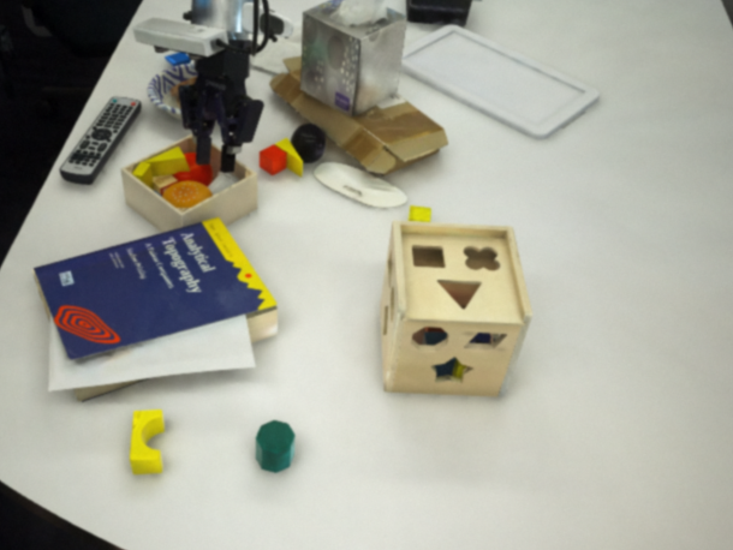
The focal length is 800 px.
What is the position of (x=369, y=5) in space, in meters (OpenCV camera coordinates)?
(0.004, -0.387, 1.157)

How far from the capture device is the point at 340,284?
103.7 cm

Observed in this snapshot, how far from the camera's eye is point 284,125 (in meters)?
1.283

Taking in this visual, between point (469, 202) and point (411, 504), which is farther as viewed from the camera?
point (469, 202)

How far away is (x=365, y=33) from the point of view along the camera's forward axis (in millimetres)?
1151

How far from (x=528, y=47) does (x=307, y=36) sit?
1.705 ft

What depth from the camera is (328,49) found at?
46.65 inches

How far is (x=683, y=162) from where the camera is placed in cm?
130.2

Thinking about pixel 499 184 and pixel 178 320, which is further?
pixel 499 184

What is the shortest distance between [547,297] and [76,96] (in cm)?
186.3

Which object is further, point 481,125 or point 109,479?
point 481,125

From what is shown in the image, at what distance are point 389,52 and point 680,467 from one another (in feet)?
2.308

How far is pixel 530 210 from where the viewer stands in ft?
3.872

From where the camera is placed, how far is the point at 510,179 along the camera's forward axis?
1231 mm

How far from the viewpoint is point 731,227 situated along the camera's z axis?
3.912 ft

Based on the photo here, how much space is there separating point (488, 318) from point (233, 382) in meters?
0.297

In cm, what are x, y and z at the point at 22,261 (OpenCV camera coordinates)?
(-44.3, -1.8, 101.6)
